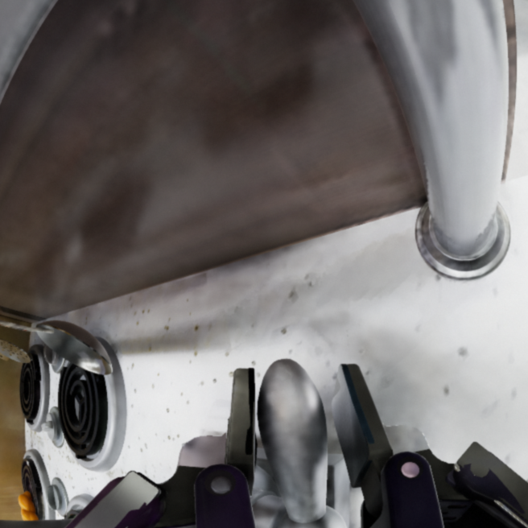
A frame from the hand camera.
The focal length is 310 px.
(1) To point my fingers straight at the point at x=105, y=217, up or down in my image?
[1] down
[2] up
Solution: [2] up
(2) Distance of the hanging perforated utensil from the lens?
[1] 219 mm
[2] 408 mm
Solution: [1] 219 mm
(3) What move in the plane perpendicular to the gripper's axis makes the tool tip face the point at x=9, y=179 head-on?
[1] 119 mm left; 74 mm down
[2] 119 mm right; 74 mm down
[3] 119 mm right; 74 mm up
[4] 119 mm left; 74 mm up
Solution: [4] 119 mm left; 74 mm up
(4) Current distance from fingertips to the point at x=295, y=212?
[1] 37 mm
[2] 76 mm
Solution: [2] 76 mm
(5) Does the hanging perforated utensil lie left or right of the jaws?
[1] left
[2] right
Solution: [1] left
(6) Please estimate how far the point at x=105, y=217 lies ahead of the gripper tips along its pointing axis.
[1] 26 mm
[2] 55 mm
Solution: [2] 55 mm
